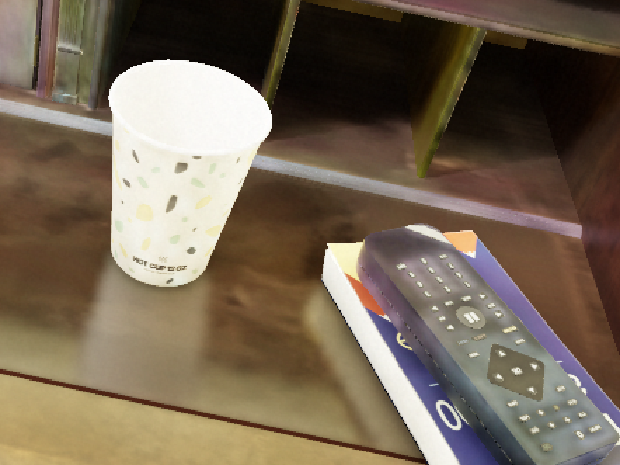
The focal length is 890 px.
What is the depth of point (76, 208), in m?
0.565
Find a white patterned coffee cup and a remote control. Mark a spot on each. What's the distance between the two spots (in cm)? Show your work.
White patterned coffee cup: pixel (156, 162), depth ≈ 45.8 cm
Remote control: pixel (408, 260), depth ≈ 49.6 cm
Difference in the image plane ≈ 14.9 cm
Depth difference = 49.6 − 45.8 = 3.8 cm
Distance = √(difference in the image plane² + depth difference²) = √(14.9² + 3.8²) = 15.4 cm
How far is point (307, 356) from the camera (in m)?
0.503
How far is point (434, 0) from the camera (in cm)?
57.5
